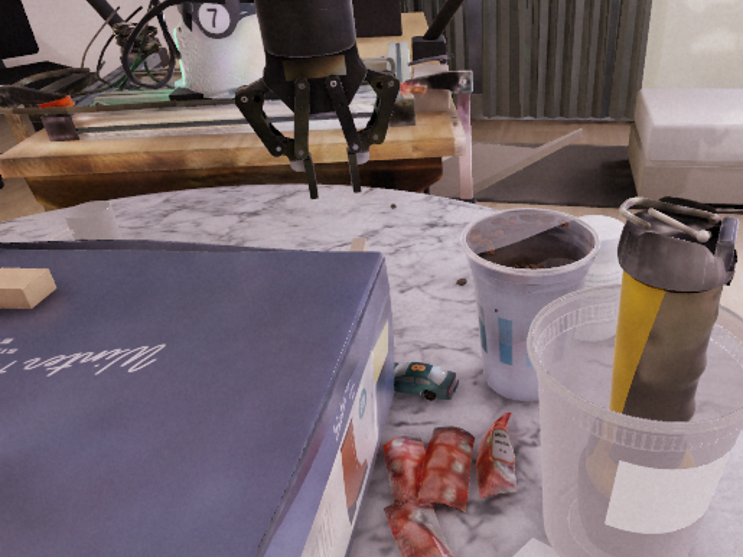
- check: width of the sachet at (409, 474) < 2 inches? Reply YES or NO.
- YES
